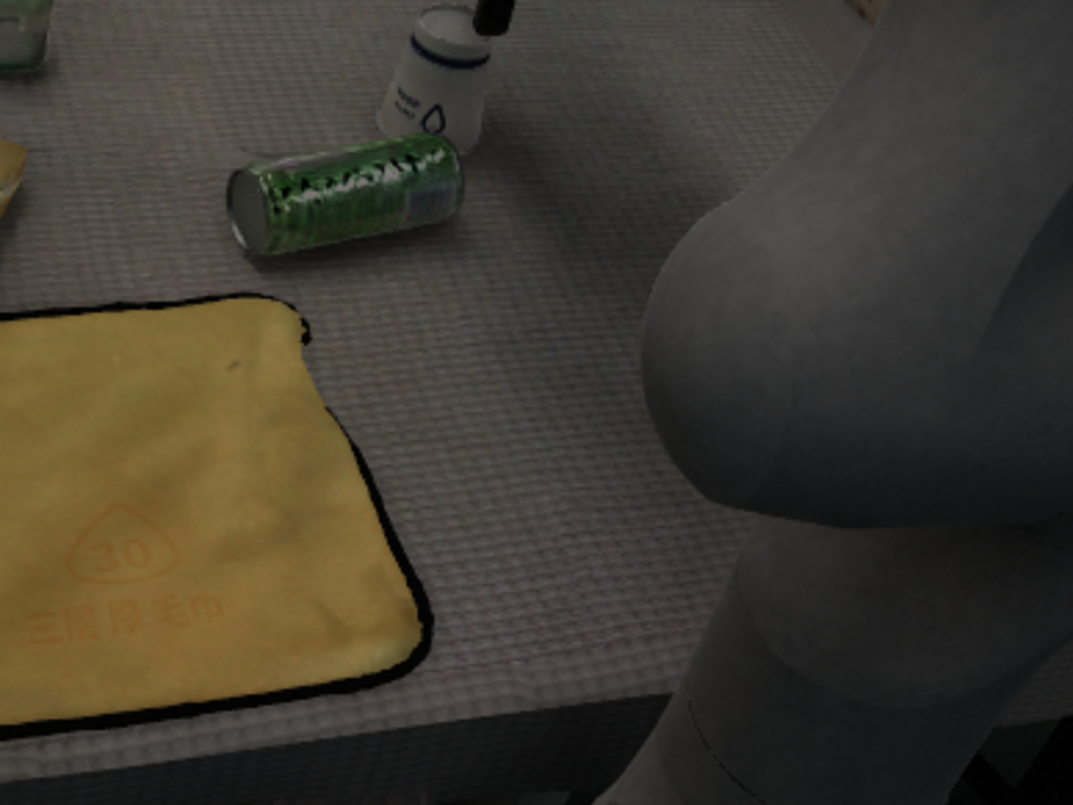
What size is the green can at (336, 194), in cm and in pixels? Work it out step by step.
Real span ≈ 14.9 cm
Endpoints: (226, 214), (464, 171)
Apparent span = √((464 - 226)² + (214 - 171)²) = 242 px
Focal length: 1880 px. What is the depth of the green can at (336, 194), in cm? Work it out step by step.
Depth = focal length × real span / apparent span = 1880 × 14.9 / 242 = 115.8 cm
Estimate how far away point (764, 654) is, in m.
0.677
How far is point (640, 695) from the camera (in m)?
0.940
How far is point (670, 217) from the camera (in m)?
1.253
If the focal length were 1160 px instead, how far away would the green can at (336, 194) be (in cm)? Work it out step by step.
Depth = focal length × real span / apparent span = 1160 × 14.9 / 242 = 71.4 cm
